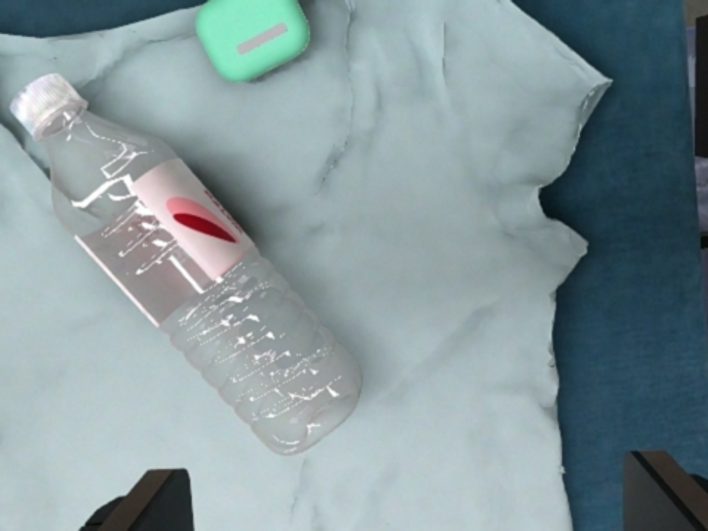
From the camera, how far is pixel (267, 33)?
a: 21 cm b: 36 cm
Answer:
b
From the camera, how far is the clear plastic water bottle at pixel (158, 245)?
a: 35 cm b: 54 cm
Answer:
a
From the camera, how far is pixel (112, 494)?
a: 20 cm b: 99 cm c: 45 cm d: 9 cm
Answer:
c
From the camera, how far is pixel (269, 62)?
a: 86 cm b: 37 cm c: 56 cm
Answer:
b
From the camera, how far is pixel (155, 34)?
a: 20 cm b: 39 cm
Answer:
b
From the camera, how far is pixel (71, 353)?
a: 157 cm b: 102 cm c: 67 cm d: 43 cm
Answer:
d
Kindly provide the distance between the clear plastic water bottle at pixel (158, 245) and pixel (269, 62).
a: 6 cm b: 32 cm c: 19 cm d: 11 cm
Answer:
d
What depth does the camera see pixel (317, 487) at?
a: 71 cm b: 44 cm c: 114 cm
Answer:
b
